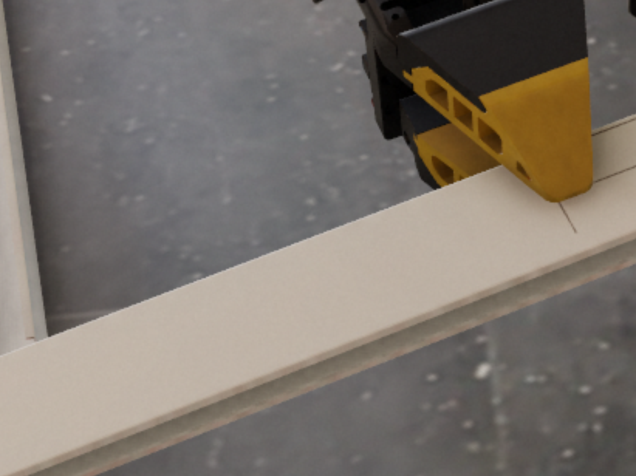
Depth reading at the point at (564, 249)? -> 73.2 centimeters.
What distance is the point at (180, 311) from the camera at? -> 73.3 centimeters.
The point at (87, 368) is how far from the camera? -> 72.5 centimeters.
